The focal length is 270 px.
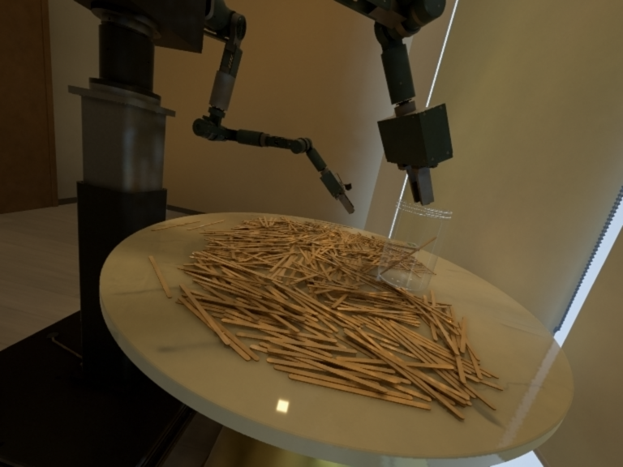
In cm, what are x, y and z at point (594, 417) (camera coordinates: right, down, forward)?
(38.7, 25.1, 37.1)

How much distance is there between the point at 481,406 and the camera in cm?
27.1

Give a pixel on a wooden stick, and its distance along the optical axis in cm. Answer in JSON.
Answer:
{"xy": [405, 400], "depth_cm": 25.7}

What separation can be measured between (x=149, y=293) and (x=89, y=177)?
1.458ft

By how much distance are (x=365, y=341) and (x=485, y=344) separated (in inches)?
7.44

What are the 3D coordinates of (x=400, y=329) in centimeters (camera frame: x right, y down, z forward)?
(12.3, 13.3, 37.6)

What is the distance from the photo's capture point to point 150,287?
14.14 inches

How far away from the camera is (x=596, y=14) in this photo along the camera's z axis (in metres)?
0.530

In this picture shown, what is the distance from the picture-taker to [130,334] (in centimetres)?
27.2

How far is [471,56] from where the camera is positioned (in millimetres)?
1109

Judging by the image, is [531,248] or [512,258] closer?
[531,248]

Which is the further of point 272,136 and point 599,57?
point 272,136

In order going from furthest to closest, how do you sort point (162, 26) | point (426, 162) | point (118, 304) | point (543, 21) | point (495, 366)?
point (543, 21), point (162, 26), point (426, 162), point (495, 366), point (118, 304)

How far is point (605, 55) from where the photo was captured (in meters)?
0.490

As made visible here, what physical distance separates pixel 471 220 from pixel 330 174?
1.521 ft

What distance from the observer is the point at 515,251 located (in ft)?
2.002

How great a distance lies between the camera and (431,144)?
41.4 centimetres

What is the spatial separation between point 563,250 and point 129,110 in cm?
88.5

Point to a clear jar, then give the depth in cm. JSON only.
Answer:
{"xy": [429, 230], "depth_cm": 48.2}
